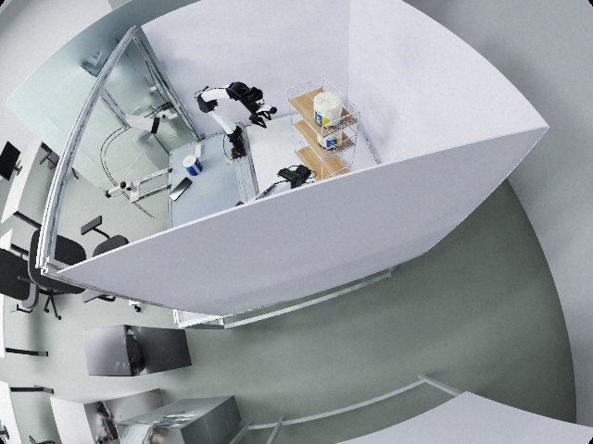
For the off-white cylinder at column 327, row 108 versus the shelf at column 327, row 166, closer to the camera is the off-white cylinder.
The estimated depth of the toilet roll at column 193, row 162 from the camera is 143 centimeters.
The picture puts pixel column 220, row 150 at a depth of 158 centimeters.
